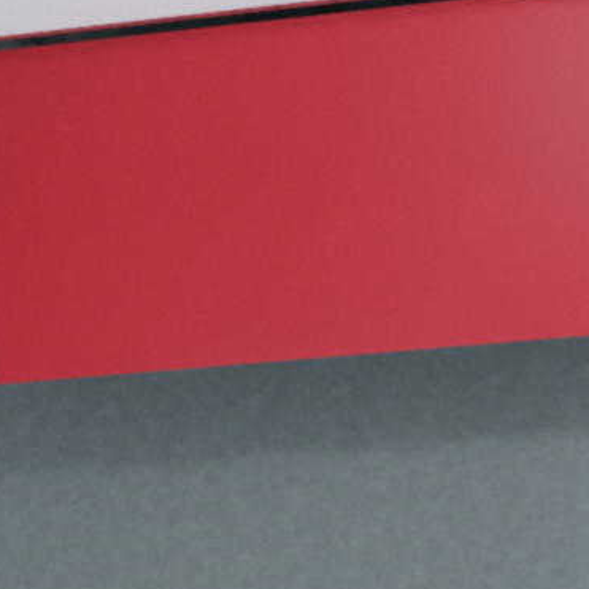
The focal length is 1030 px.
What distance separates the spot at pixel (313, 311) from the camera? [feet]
about 6.1 feet
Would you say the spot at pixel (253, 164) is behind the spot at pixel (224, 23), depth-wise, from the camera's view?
no
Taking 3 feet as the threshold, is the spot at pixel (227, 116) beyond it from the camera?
yes
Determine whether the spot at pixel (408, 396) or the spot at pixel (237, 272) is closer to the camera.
the spot at pixel (237, 272)
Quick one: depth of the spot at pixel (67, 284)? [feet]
about 6.2 feet
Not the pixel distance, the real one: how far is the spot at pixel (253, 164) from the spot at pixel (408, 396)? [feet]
about 3.0 feet
